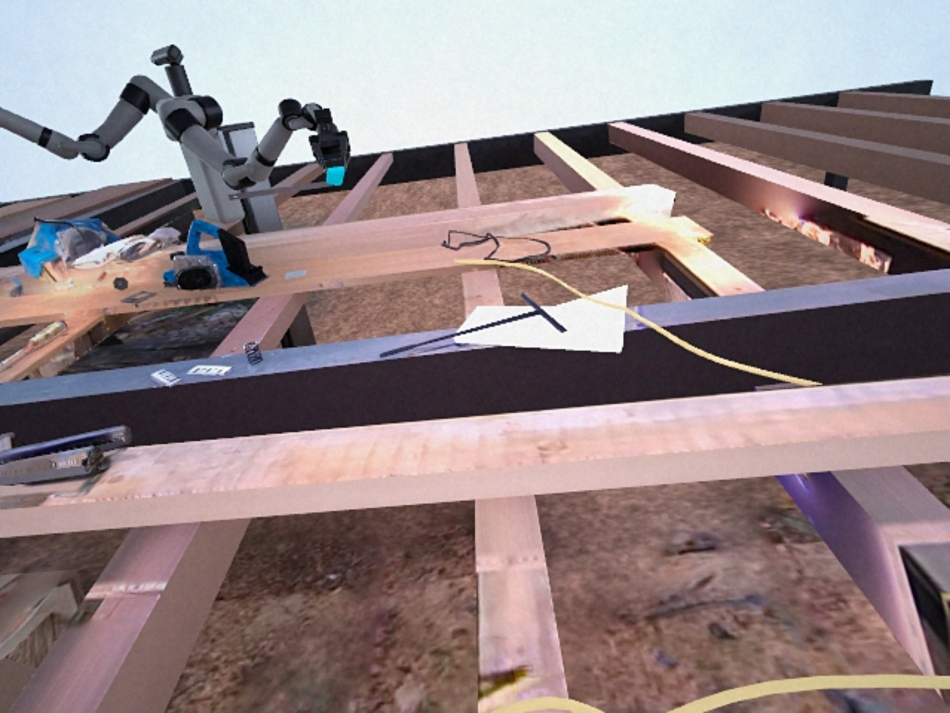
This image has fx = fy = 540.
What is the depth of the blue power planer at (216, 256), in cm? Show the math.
True size ≈ 15.7 cm
Edge pixels: (216, 225), (216, 289)
Size in pixels = 289 − 225 = 64 px
Depth = focal length × true size ÷ size in pixels = 540 × 15.7 ÷ 64 = 132.5 cm
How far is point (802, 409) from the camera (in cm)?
76.6
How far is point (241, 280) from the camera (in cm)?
135.7
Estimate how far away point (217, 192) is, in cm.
187.0
